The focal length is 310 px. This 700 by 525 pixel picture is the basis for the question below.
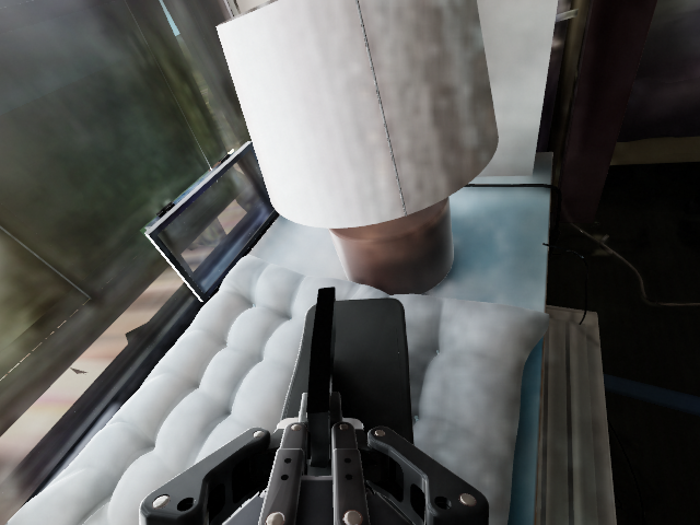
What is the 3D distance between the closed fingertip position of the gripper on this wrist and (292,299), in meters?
0.209

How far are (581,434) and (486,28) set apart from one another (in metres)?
0.561

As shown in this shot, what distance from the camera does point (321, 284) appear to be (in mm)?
394

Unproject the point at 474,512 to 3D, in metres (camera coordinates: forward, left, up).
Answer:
(0.112, -0.044, -0.089)

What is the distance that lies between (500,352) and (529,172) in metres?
0.354

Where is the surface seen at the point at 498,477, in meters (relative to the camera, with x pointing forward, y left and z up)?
(0.235, -0.108, -0.159)

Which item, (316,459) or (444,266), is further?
(444,266)

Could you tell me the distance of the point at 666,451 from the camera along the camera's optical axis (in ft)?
2.842

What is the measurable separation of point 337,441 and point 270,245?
47.6 cm

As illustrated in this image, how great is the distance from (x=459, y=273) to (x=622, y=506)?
2.923 feet

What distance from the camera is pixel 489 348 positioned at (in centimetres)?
29.5

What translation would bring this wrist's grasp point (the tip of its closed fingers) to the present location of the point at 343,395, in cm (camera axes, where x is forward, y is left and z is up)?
(4.5, -1.3, -1.1)

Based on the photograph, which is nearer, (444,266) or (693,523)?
(444,266)

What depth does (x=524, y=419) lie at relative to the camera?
0.943ft

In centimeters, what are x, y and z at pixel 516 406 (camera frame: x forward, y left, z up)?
(27.4, -14.2, -12.4)

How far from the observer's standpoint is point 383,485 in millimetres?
151

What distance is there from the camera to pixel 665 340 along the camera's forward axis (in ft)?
3.440

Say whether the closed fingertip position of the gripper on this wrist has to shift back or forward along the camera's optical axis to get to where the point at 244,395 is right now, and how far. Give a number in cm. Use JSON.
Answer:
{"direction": "forward", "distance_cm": 11.2}

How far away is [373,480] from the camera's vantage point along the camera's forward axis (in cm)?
15.1

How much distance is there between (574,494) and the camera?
0.404 meters

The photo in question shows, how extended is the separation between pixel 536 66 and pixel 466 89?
0.858 ft

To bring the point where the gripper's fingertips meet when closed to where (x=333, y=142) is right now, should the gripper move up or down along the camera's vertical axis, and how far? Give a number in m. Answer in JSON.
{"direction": "up", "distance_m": 0.190}

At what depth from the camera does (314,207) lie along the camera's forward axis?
10.97 inches

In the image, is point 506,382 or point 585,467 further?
point 585,467

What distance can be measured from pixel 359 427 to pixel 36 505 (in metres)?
0.352

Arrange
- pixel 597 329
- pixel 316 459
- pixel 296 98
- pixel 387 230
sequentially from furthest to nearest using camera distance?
pixel 597 329 → pixel 387 230 → pixel 296 98 → pixel 316 459

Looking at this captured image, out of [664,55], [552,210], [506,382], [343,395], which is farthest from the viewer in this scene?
[552,210]
